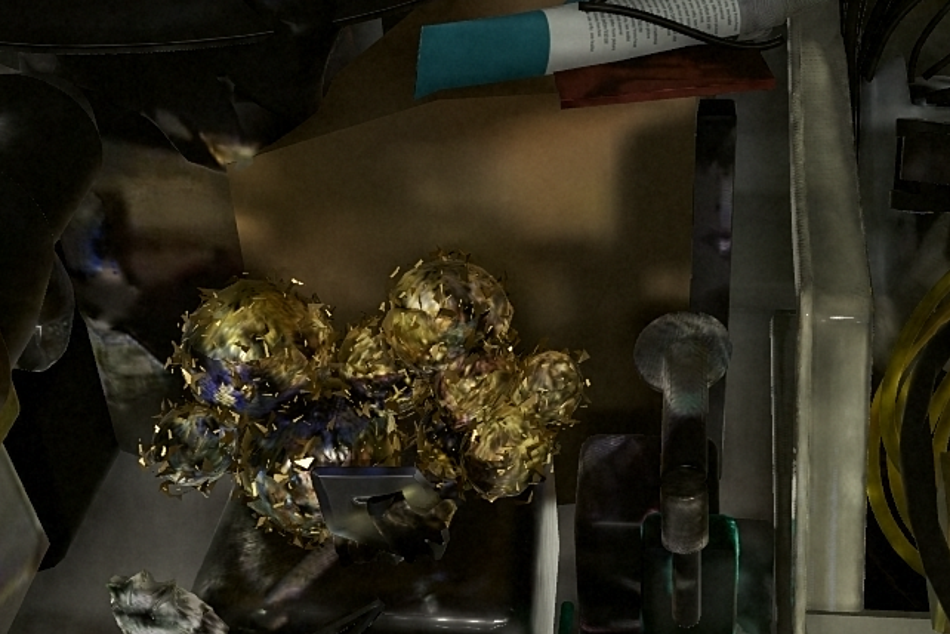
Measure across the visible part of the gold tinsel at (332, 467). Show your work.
Real span ≈ 13.0 cm
Edge pixels: (154, 435), (556, 509)
Apparent span = √((556 − 154)² + (509 − 435)²) = 409 px
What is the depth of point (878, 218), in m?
0.508
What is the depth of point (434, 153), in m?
0.451
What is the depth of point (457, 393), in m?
0.395
